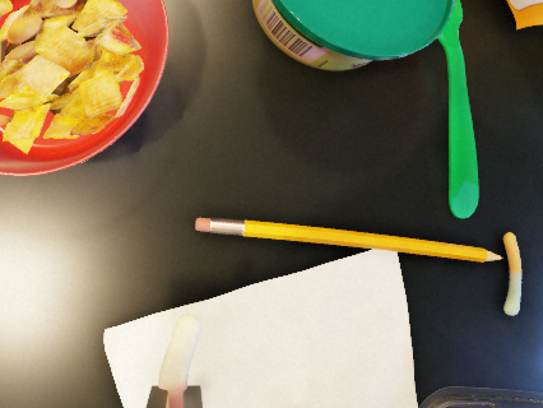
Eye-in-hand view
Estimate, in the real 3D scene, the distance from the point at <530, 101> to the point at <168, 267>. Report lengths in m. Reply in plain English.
The point at <530, 101> and the point at <168, 267> are 0.255m apart.

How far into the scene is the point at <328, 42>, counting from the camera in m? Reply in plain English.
The camera sees the point at <328, 42> at a depth of 0.183m.

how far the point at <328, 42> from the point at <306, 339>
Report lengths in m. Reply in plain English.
A straight line from the point at <328, 42> to the point at <306, 339> would be 0.152m long.

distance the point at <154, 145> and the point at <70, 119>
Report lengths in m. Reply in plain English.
A straight line from the point at <154, 145> to the point at <70, 119> would be 0.045m long.

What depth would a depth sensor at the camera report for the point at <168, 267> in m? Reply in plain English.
The picture puts the point at <168, 267> at a depth of 0.237m.

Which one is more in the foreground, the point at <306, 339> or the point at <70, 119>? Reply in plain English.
When the point at <306, 339> and the point at <70, 119> are compared by distance to the camera, the closer is the point at <70, 119>.

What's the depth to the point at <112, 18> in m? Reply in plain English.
The camera sees the point at <112, 18> at a depth of 0.204m.

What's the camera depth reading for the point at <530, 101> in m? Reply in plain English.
The distance from the camera to the point at <530, 101> is 0.288m.

